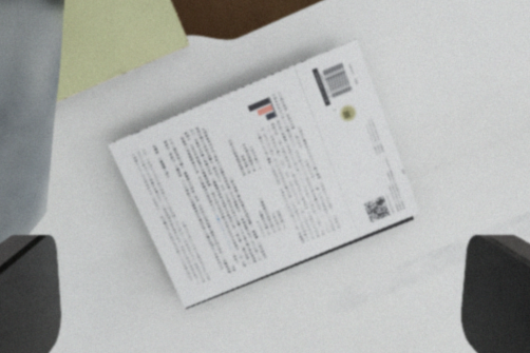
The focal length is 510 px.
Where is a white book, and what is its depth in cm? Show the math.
Location: (322, 187)
Opposite edges: (146, 227), (388, 125)
Span in the image = √((388 - 146)² + (227 - 125)²) = 263 px
Physical span ≈ 25.6 cm
Depth = focal length · physical span / span in the image = 510 · 25.6 / 263 = 49.6 cm
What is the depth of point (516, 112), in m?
0.545
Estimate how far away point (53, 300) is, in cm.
9.8
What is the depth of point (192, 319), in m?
0.581
